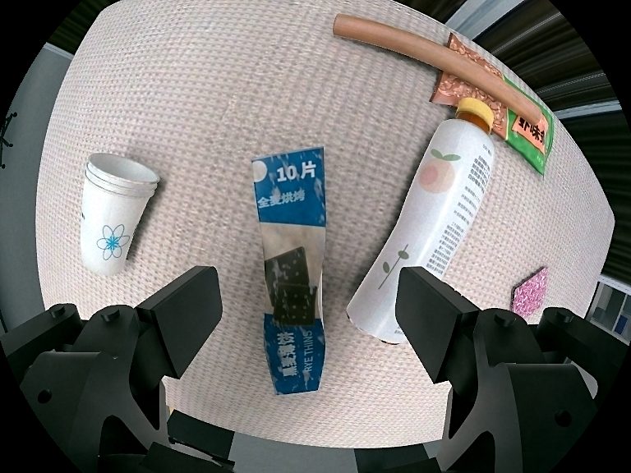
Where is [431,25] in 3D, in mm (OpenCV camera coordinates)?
(131, -239, 155)

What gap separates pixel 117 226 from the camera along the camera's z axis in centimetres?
14.3

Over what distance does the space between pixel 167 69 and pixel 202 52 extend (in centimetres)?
4.2

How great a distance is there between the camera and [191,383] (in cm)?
22.3

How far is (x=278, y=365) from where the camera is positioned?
16.2 cm

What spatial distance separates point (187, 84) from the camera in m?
0.163

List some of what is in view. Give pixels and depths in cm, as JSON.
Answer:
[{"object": "white bottle", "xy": [452, 189], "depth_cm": 13.6}, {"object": "white paper cups", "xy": [113, 183], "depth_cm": 12.4}, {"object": "brown rod", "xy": [509, 95], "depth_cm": 13.7}, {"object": "pink playing cards", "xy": [537, 291], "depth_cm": 21.4}, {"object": "blue food package", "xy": [286, 282], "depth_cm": 15.2}]

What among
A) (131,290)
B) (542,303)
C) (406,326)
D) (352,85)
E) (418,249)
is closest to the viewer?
(406,326)

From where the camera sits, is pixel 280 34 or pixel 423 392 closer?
pixel 280 34

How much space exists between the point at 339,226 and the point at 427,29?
0.246 metres

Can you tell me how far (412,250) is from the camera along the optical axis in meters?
0.149

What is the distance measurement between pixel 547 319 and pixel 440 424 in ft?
1.401

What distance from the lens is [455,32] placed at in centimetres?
15.6

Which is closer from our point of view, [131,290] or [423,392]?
[131,290]

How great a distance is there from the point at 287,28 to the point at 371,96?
110 millimetres

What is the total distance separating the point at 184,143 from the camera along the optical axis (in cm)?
17.4

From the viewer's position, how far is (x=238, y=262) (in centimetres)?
19.8

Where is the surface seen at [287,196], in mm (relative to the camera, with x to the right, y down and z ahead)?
(-17, -25, 143)
